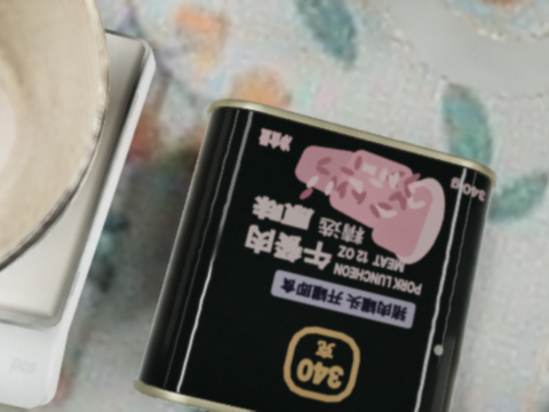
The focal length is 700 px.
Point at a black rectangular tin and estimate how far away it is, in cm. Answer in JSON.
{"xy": [384, 234], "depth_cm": 19.7}
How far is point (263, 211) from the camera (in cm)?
19.4
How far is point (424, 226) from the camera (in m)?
0.199
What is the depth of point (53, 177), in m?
0.212
